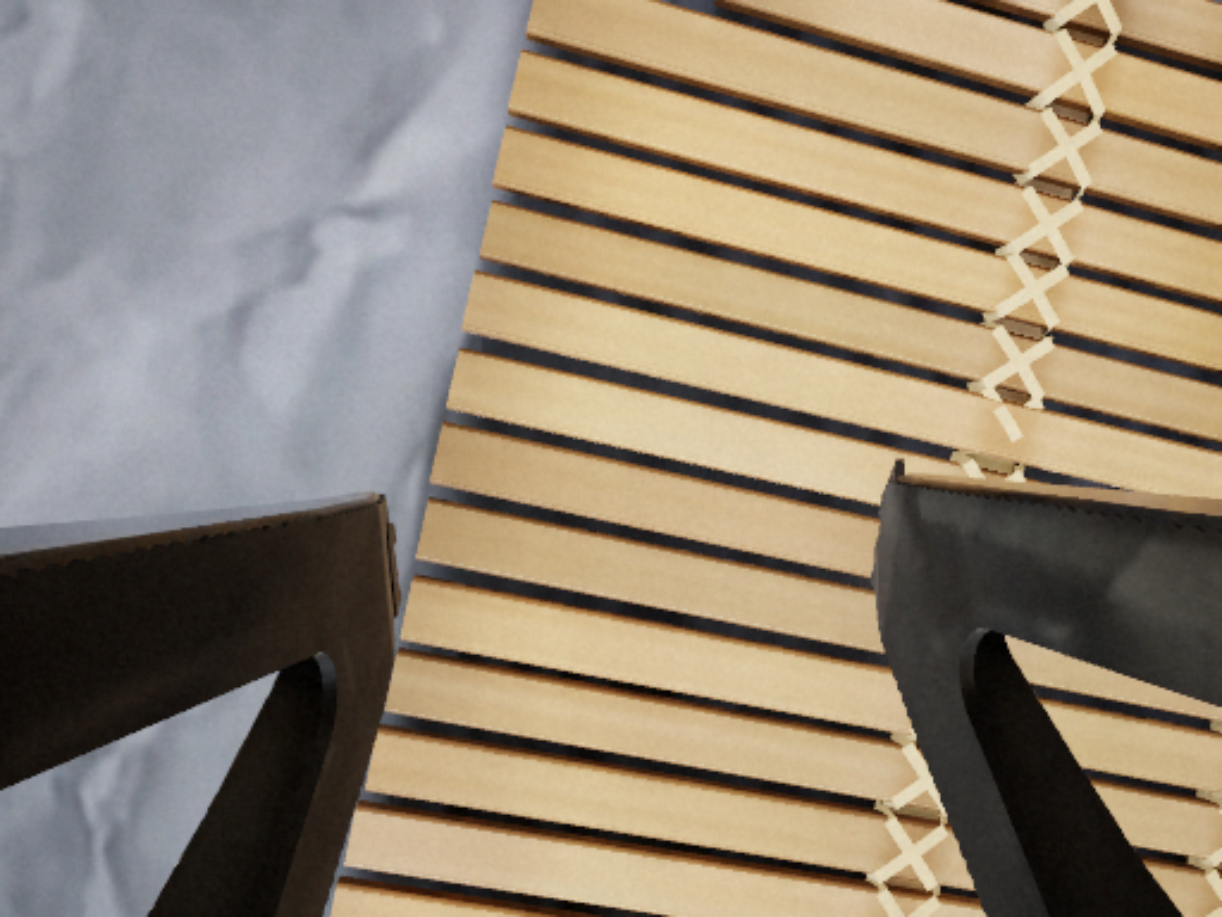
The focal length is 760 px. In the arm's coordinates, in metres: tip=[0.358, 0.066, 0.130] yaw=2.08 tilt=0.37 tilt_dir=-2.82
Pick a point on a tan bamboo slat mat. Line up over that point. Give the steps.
Tan bamboo slat mat: pixel (1077, 48)
Going straight down, the gripper lands at: (593, 490)
Error right in the picture ≈ 0.112 m
Error up in the picture ≈ 0.101 m
Picture right, in the arm's axes = (cos(yaw), sin(yaw)) = (cos(2.08), sin(2.08)) = (-0.487, 0.873)
Picture up, in the arm's axes = (-sin(yaw), cos(yaw)) = (-0.873, -0.487)
Move = error right × picture right + error up × picture up = 0.112 × (-0.487, 0.873) + 0.101 × (-0.873, -0.487) = (-0.143, 0.049) m
New position = tip + move = (0.358, 0.066) + (-0.143, 0.049) = (0.215, 0.115) m
Distance to move = √((-0.143)² + 0.049²) = 0.151 m
Lined up to begin with (within 0.02 m)? 0.151 ≥ 0.02, so no
